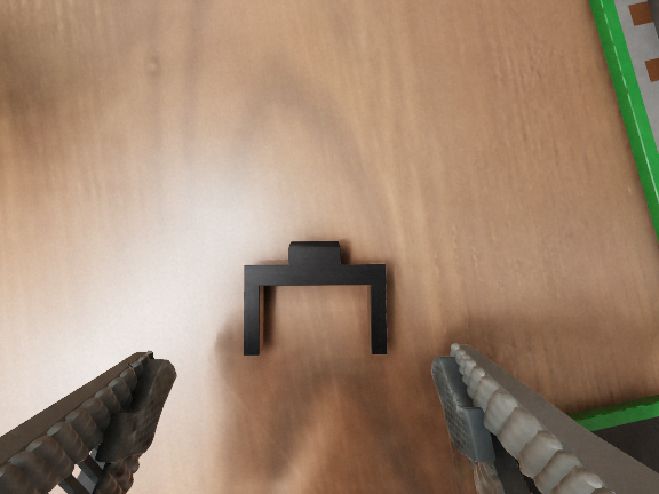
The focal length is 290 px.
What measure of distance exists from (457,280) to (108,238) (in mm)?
145

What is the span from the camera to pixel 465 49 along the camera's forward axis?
4.89 inches

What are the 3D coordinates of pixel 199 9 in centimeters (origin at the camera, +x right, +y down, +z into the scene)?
(-5.7, -10.3, 12.3)

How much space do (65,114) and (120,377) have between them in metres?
0.116

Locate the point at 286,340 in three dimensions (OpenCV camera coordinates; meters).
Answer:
(-0.018, 0.038, 0.116)

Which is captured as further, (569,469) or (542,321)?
(542,321)

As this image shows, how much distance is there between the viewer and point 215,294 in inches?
4.58

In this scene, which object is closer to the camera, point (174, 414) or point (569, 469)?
point (569, 469)

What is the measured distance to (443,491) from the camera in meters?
0.114

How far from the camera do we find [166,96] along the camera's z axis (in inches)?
4.74

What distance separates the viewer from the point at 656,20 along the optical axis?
0.120 metres

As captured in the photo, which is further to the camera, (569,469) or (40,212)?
(40,212)

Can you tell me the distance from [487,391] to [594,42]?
0.498 feet

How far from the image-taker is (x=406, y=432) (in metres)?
0.115

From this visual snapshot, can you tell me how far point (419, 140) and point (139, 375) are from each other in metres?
0.129

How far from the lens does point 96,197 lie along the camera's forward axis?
0.385 feet

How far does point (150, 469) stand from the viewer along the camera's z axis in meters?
0.112

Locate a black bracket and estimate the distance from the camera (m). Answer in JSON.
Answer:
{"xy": [311, 257], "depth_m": 0.110}
